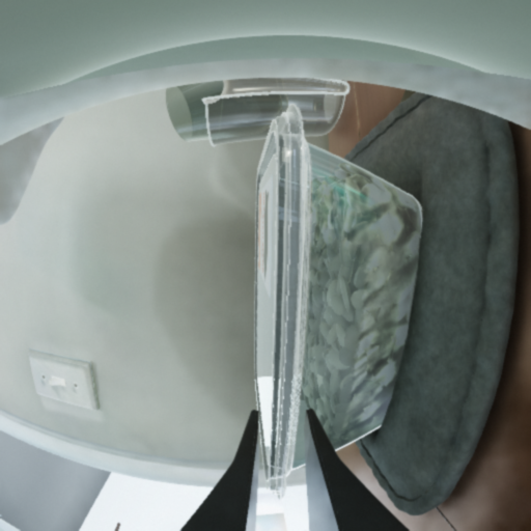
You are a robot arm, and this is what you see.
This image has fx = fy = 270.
gripper lateral delta to the clear plastic package seen at (339, 302): right by 0.8 inches
sensor-to-clear plastic package seen at (339, 302) distance: 3.9 inches
L/R of pixel (47, 238) w.r.t. gripper: left
pixel (415, 327) vs pixel (226, 399) closer to fingers: pixel (415, 327)
Image up/down needed from the gripper's centerline for the clear plastic package seen at (339, 302): up
